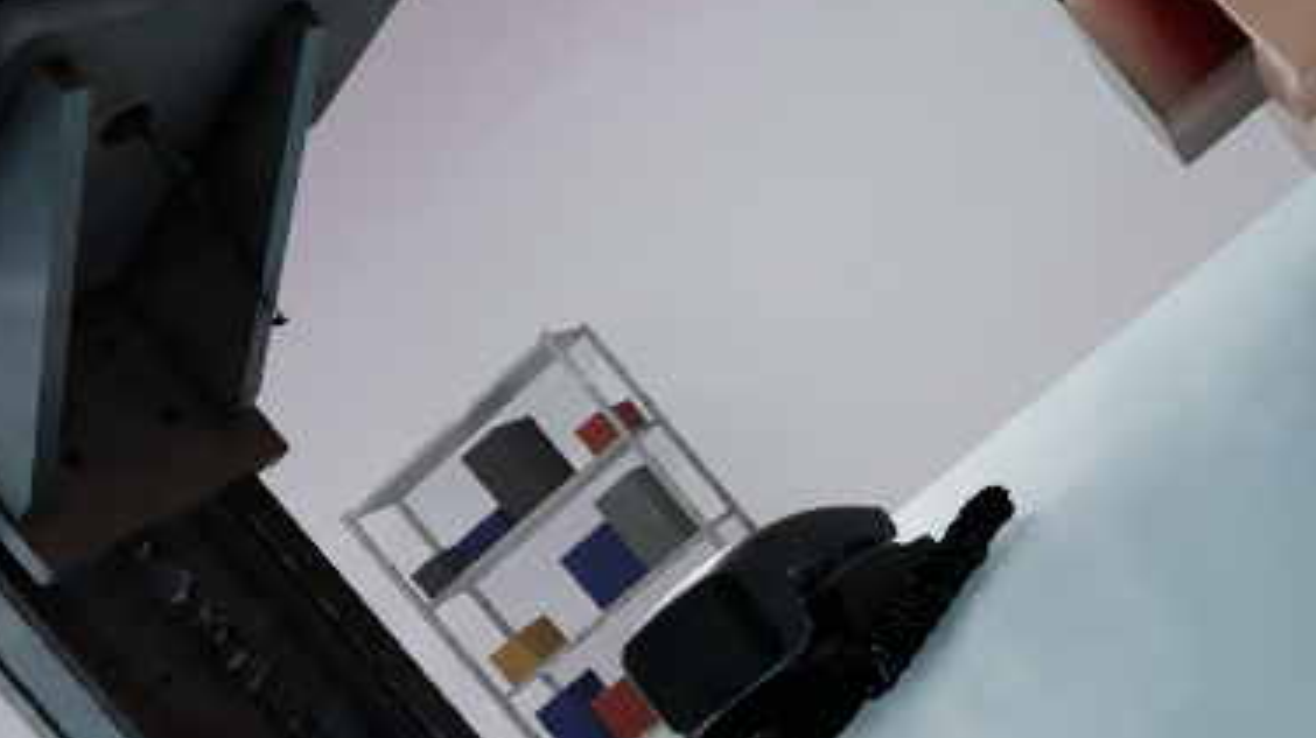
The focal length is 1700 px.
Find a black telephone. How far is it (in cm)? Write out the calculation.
Position in the image: (750, 638)
Opposite edges: (723, 549), (801, 653)
Apparent size = √((801 - 723)² + (653 - 549)²) = 130 px
Actual size ≈ 4.2 cm
Distance from the camera = focal length × actual size / apparent size = 1700 × 4.2 / 130 = 54.9 cm
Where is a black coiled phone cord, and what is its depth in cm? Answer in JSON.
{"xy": [960, 540], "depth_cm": 64.5}
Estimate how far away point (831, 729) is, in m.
0.522
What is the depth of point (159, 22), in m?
0.622
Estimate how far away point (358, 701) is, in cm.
84.7
